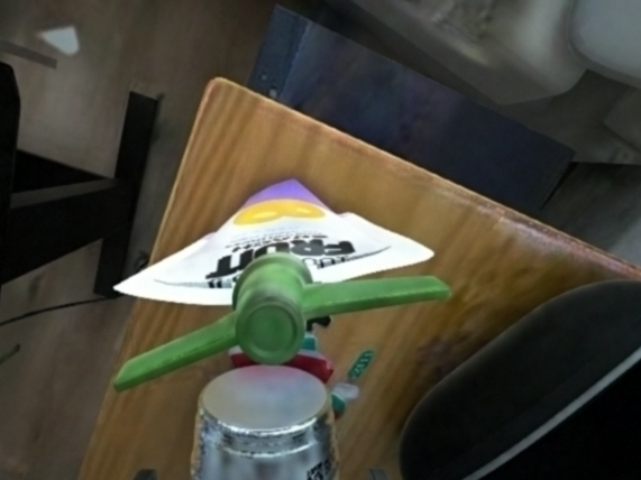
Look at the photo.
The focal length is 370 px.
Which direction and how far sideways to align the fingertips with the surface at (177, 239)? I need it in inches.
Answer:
From here, 1.9 inches left.
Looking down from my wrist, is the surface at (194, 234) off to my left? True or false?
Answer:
true
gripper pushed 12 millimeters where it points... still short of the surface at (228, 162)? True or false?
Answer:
true
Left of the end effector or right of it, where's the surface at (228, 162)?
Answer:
From what I can see, left.
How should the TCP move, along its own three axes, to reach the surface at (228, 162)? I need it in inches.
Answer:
Go 0.7 inches left, 5.6 inches up and 1.0 inches forward.
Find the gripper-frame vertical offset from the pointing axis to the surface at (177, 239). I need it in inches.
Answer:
The up/down move of the end effector in its own frame that lines it up with the surface at (177, 239) is 4.1 inches up.
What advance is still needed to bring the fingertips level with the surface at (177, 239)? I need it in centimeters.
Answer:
Still 3.6 centimeters.
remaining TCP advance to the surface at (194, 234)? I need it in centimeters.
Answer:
About 3.6 centimeters, forward only.
